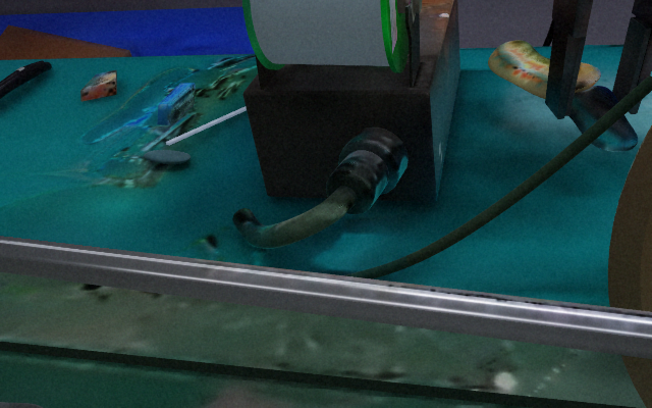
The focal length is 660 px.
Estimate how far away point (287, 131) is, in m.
0.357
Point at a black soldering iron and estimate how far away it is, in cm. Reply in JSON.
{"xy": [37, 67], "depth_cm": 58.5}
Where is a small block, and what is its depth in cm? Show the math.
Location: (99, 87)
Edge pixels: (81, 89), (116, 82)
Apparent span = √((116 − 81)² + (89 − 82)²) = 36 px
Physical span ≈ 2.9 cm
Depth = focal length × physical span ÷ apparent span = 660 × 2.9 ÷ 36 = 53.2 cm
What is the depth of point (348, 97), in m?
0.336
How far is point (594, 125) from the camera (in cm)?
26.5
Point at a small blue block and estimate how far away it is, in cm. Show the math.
Location: (167, 114)
Edge pixels: (157, 122), (195, 86)
Apparent span = √((195 − 157)² + (122 − 86)²) = 52 px
Physical span ≈ 4.0 cm
Depth = focal length × physical span ÷ apparent span = 660 × 4.0 ÷ 52 = 50.8 cm
